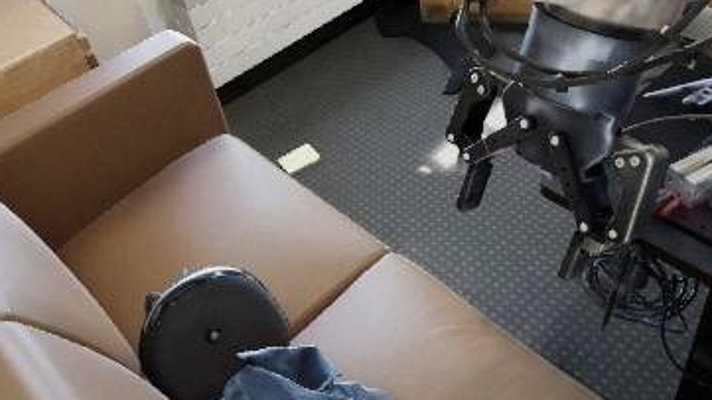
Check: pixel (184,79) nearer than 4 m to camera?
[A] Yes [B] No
[A] Yes
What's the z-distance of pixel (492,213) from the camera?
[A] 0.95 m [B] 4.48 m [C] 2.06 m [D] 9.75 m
[C] 2.06 m
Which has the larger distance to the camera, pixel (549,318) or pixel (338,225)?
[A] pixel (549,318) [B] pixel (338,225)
[A] pixel (549,318)
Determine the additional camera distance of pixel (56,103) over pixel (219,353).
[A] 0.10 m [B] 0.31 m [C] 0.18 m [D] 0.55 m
[B] 0.31 m
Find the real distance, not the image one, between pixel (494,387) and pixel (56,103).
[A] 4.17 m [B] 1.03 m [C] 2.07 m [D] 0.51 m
[B] 1.03 m
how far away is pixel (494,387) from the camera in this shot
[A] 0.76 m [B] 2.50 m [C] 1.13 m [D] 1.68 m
[C] 1.13 m
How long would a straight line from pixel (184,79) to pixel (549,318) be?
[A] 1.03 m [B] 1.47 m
[A] 1.03 m
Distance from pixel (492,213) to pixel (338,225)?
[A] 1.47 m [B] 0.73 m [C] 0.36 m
[B] 0.73 m
